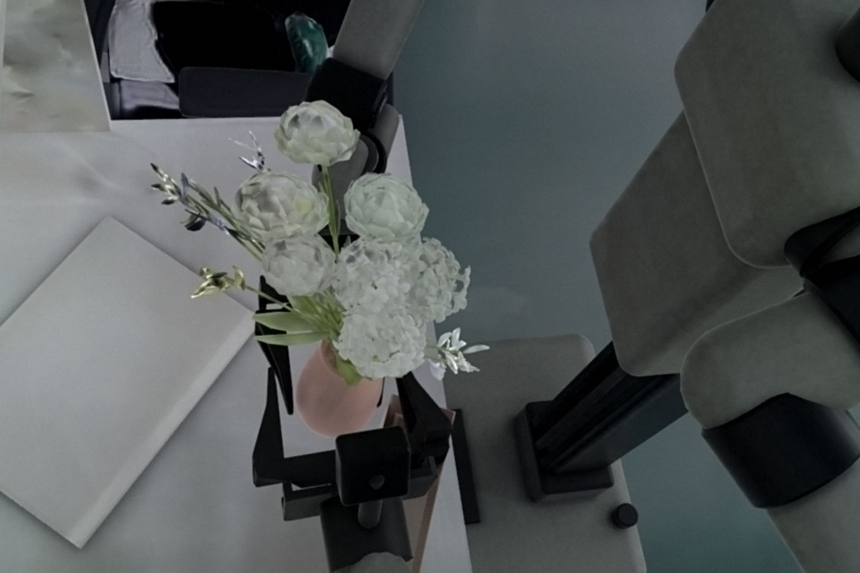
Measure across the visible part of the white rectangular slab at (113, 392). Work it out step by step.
Physical size ≈ 21.8 cm
Edge pixels: (13, 312), (170, 437)
Apparent size = √((170 - 13)² + (437 - 312)²) = 201 px
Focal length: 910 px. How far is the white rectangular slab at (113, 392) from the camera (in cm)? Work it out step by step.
Distance = focal length · physical size / apparent size = 910 · 21.8 / 201 = 98.7 cm
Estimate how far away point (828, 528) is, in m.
0.573
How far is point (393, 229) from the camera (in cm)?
50.1
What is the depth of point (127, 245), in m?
1.033
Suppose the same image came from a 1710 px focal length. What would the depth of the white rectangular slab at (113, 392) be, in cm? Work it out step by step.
Distance = focal length · physical size / apparent size = 1710 · 21.8 / 201 = 185.5 cm
